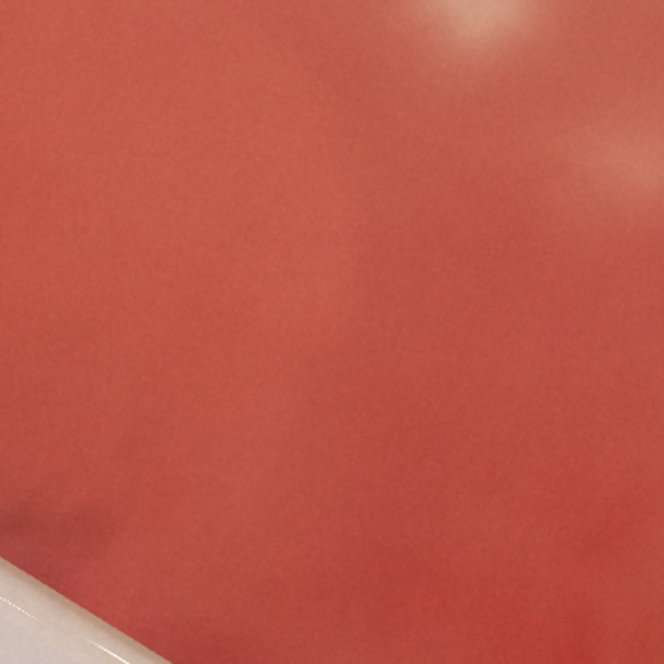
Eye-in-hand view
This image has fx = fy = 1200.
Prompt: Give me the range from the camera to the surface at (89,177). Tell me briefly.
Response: Roughly 17.1 cm.

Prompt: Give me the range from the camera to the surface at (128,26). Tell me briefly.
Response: Roughly 17.0 cm.

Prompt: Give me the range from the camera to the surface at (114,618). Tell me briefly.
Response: Roughly 17.8 cm.

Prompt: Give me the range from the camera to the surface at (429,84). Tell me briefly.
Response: Roughly 18.7 cm.

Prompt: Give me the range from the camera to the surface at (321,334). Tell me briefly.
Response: Roughly 18.5 cm.

